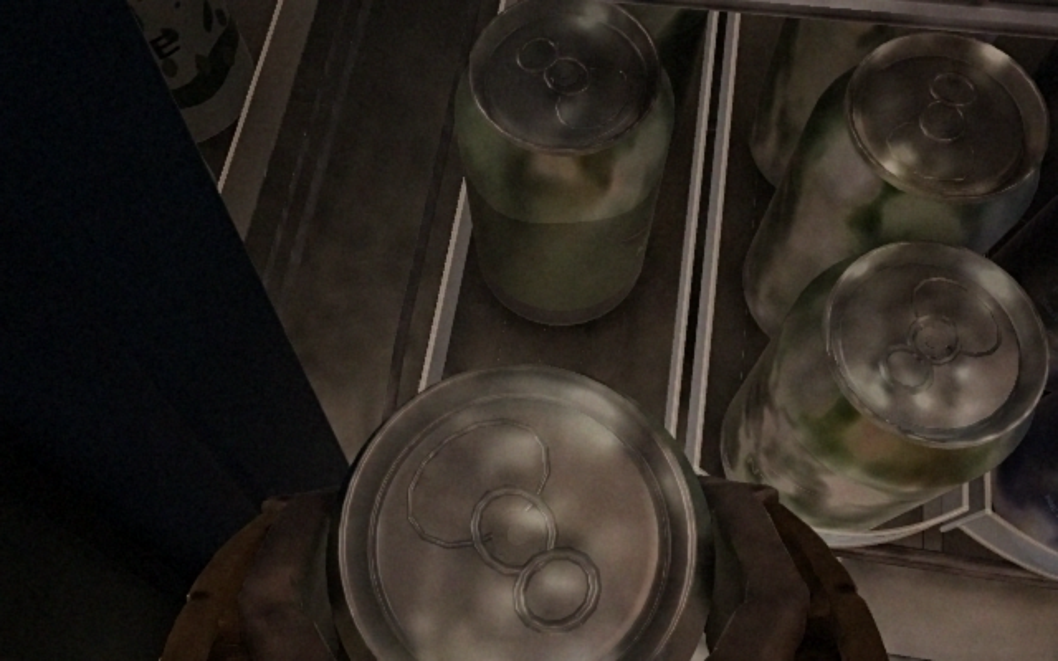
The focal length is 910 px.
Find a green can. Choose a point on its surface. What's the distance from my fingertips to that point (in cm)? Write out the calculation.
Where the fingertips would meet: pixel (520, 515), depth: about 19.1 cm
Green can: pixel (957, 336), depth: about 22.3 cm
Ahead = object depth - fingertip depth = 22.3 - 19.1 = 3.2 cm
Right of the fingertips: about 10.8 cm
Down from the fingertips: about -3.7 cm
Distance = sqrt(ahead^2 + right^2 + down^2) = sqrt(3.2^2 + 10.8^2 + (-3.7)^2) = 11.9 cm
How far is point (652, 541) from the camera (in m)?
0.139
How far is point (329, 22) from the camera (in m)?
0.541
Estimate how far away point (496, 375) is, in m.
0.146
